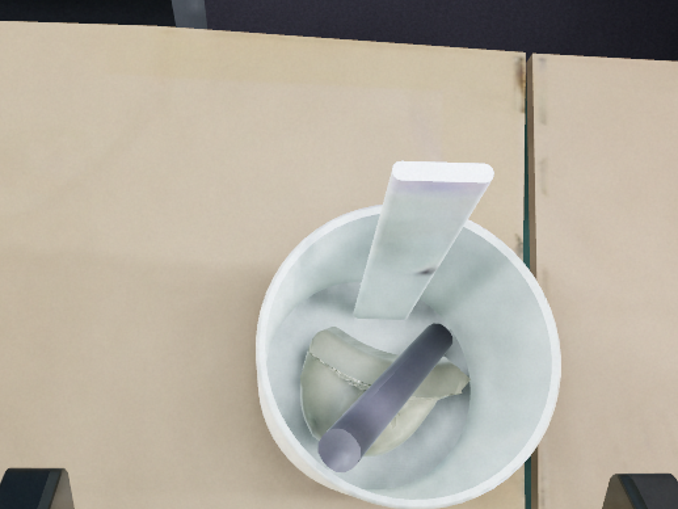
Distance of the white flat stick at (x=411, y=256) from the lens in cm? 21.9
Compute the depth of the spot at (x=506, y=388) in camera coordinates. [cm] 26.1
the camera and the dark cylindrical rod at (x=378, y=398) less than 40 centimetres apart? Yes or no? Yes
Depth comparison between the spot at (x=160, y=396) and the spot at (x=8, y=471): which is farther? spot at (x=160, y=396)
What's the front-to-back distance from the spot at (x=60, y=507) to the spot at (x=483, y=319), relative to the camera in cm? 18.4
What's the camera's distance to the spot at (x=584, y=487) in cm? 30.4
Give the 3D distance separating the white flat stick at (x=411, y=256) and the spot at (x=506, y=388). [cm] 6.8
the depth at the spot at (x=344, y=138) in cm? 33.1
